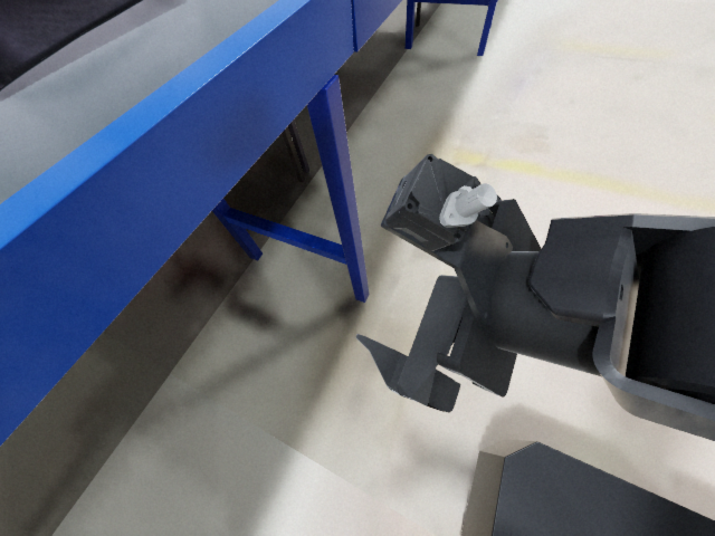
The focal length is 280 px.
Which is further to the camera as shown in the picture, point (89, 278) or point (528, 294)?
point (89, 278)

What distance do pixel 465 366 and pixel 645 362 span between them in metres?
0.063

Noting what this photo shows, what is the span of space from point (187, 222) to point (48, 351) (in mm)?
147

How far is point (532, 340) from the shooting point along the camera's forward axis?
13.0 centimetres

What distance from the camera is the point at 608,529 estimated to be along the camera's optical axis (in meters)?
0.560

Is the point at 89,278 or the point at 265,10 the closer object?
the point at 89,278

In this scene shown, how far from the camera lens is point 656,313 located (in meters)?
0.103

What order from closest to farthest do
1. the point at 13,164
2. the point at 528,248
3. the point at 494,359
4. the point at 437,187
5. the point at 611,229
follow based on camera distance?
the point at 437,187 < the point at 611,229 < the point at 494,359 < the point at 528,248 < the point at 13,164

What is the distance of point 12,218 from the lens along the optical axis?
18.3 cm

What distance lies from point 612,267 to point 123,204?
317 millimetres

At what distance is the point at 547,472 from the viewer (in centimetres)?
61.3

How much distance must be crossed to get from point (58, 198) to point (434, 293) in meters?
0.258

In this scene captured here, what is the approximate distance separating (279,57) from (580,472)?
0.951 m

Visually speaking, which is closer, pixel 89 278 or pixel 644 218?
pixel 644 218

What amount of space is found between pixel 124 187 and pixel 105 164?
0.067 ft

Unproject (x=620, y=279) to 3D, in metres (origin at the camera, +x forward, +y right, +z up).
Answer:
(0.105, 0.099, -0.004)

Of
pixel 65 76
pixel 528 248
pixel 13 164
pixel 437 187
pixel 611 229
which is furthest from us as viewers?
pixel 65 76

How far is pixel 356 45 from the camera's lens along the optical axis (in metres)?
0.460

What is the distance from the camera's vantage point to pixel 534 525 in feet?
1.881

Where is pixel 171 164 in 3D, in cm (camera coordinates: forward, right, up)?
(25.0, -16.8, 9.4)

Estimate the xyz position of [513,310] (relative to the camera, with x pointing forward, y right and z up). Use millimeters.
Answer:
(133, 75, -21)

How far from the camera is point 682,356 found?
0.295 feet

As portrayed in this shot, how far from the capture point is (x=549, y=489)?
23.59 inches
